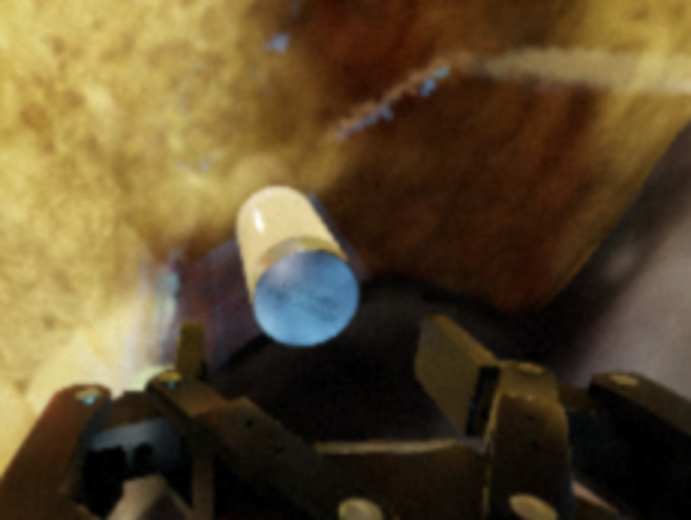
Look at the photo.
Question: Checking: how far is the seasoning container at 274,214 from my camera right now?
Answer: ~9.3 inches

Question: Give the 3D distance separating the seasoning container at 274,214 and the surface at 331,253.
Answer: ~1.9 inches

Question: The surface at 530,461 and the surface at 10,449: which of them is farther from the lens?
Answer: The surface at 10,449

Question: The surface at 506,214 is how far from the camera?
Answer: ~12.8 inches

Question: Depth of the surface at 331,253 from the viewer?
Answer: ~7.9 inches

